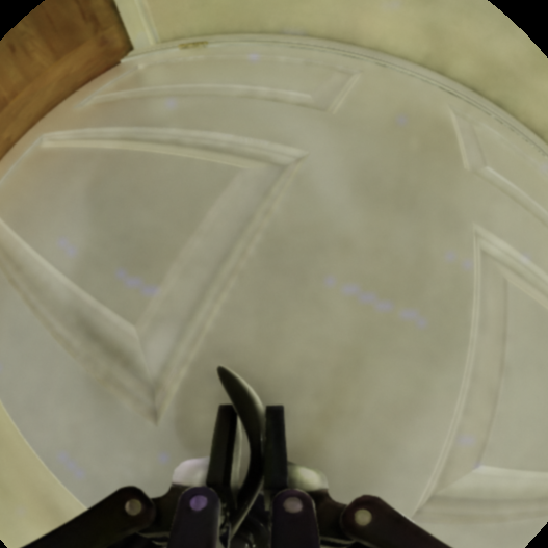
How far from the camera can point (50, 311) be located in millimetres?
160

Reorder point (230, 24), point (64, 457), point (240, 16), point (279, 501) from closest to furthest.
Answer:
point (279, 501), point (64, 457), point (240, 16), point (230, 24)

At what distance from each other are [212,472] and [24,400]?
0.206 meters

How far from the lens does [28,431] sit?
0.341 ft

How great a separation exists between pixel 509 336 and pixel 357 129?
0.844 feet

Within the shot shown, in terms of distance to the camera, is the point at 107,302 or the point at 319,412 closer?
the point at 319,412

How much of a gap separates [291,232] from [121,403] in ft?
0.543

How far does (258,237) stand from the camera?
17.6cm

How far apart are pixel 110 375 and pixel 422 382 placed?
0.207 metres

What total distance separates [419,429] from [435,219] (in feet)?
0.548

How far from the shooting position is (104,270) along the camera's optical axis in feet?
0.549

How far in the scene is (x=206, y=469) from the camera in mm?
60

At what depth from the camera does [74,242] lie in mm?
182

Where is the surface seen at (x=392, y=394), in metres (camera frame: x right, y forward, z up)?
(0.072, 0.127, -0.071)

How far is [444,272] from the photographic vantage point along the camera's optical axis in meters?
0.163

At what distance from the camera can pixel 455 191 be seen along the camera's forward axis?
0.205m

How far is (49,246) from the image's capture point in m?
0.183

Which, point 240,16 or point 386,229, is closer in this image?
point 386,229

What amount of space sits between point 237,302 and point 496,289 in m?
0.222

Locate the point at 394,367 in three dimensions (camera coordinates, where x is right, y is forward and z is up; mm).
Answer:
(74, 134, -56)

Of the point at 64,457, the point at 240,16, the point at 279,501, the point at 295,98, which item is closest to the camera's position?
the point at 279,501

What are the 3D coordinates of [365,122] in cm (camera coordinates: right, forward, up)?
(11.1, 25.4, 18.5)

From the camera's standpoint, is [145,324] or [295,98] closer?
[145,324]
